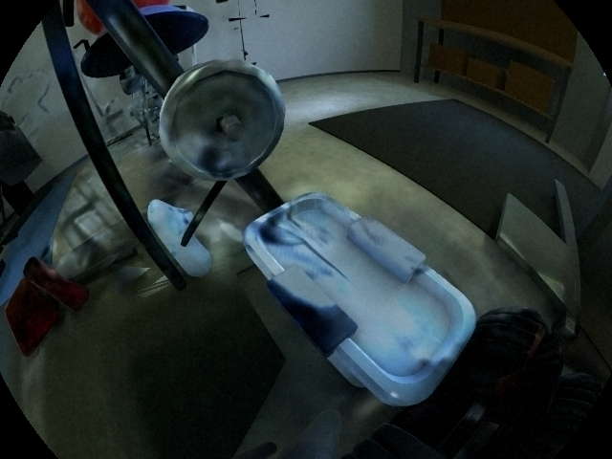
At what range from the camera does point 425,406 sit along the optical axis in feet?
0.970

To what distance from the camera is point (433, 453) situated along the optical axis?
128mm

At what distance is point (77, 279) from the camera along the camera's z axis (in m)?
0.469

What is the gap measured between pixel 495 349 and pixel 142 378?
640mm

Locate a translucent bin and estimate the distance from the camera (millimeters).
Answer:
[353,286], 240 millimeters

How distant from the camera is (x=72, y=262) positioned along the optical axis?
570mm

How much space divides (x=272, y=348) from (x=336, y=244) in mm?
271

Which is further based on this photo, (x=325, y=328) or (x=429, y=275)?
(x=429, y=275)

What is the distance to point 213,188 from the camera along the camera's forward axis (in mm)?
423

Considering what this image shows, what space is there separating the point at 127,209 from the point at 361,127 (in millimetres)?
1127

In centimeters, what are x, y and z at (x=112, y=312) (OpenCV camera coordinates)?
(-52.7, 22.5, 45.0)

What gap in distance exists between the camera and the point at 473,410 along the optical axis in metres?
0.196

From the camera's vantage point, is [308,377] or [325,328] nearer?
[325,328]

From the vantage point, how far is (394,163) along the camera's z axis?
2.825ft

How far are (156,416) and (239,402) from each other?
0.193 meters

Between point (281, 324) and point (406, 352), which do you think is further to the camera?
point (281, 324)

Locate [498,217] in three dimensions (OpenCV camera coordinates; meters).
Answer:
(0.680, -0.042, 0.623)

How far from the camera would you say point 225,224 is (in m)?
0.661
